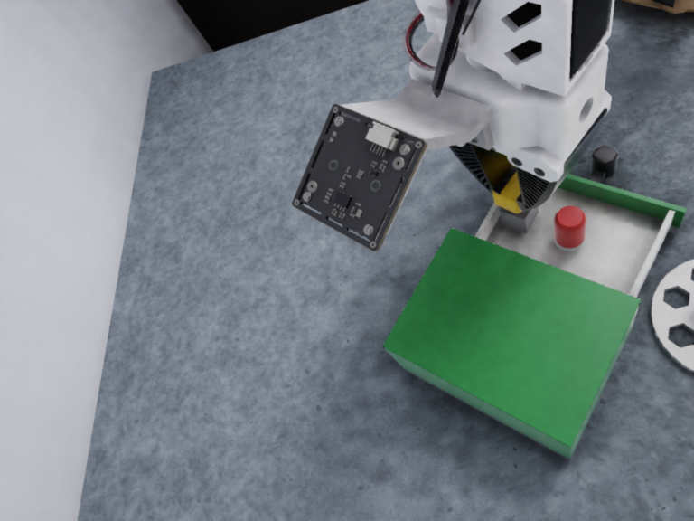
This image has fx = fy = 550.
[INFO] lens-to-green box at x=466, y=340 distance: 25.4 cm
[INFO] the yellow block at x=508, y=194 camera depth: 27.7 cm
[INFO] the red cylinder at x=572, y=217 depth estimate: 27.5 cm
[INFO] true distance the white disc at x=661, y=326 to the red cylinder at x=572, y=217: 6.8 cm
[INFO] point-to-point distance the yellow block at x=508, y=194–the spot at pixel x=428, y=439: 13.1 cm
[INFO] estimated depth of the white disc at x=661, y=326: 26.8 cm
